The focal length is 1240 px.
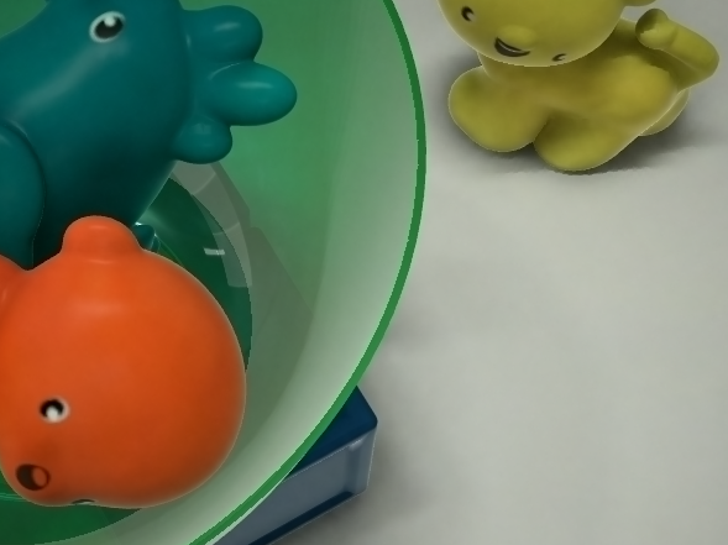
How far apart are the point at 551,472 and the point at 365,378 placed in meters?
0.053

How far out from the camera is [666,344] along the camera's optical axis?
0.327 meters

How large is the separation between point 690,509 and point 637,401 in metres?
0.030

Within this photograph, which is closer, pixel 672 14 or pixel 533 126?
pixel 533 126

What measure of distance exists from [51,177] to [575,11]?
0.430 feet

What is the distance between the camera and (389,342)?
0.324 metres

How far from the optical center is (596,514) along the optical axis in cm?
30.7

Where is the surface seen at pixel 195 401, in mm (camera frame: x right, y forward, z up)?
(-27, 203, -21)

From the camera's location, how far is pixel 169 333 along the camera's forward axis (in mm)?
199

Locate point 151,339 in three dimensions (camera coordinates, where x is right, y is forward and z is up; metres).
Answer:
(-0.034, 0.197, -0.011)

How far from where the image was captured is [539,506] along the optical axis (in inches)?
12.10

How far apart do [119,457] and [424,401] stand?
0.127 meters

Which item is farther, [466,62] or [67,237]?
[466,62]

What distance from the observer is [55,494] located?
208mm

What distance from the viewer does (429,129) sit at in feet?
1.155

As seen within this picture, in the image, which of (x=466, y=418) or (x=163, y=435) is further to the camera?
(x=466, y=418)

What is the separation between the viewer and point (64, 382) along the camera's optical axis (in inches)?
7.75
